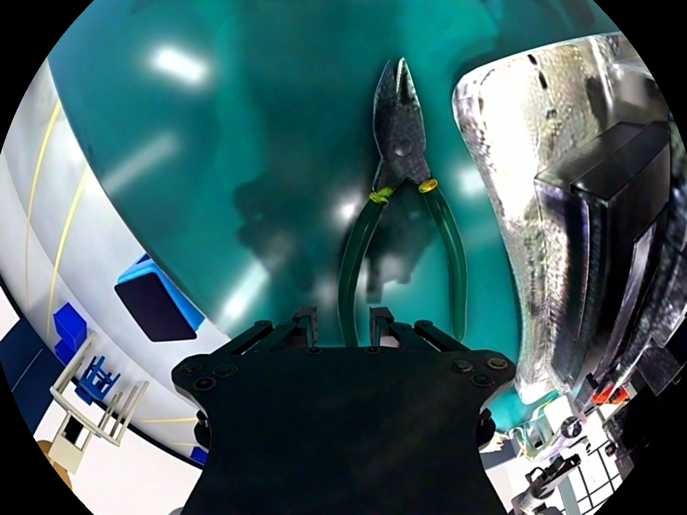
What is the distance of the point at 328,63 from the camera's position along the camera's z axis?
81mm

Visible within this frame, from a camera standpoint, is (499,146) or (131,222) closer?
(499,146)

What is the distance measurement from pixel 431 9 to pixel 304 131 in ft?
0.279

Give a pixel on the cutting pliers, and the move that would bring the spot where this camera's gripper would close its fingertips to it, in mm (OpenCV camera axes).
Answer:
(403, 124), offset (24, -85, -38)

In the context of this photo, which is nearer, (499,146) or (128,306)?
(499,146)

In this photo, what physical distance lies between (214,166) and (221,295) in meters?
0.077

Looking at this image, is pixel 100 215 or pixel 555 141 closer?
pixel 555 141

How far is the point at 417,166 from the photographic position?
9.5 centimetres

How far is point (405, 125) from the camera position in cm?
8.6

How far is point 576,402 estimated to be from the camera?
82 millimetres

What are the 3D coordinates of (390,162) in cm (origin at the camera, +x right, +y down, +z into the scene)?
(1.9, -3.8, 9.4)

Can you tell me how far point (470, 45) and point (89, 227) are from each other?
1866mm

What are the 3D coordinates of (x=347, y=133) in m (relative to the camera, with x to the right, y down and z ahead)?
(0.002, -0.053, 0.096)

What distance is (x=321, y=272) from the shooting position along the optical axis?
0.422 ft

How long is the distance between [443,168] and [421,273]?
0.056 meters

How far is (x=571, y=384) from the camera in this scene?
99 mm

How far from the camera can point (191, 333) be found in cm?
68.6

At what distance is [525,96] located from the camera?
0.063 meters
